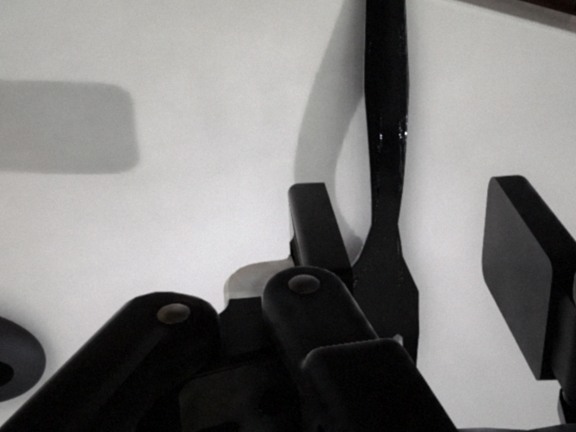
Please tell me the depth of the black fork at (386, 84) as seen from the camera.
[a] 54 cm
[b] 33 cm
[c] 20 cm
c

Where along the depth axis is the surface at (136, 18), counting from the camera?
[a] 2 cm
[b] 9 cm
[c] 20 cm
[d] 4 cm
c

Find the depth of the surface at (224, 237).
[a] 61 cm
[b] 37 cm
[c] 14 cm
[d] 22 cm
d

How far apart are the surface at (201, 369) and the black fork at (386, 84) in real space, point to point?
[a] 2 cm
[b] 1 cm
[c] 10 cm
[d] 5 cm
c

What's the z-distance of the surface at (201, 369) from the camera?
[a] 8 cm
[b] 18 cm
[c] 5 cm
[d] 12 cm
d

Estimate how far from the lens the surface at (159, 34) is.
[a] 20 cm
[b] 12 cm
a

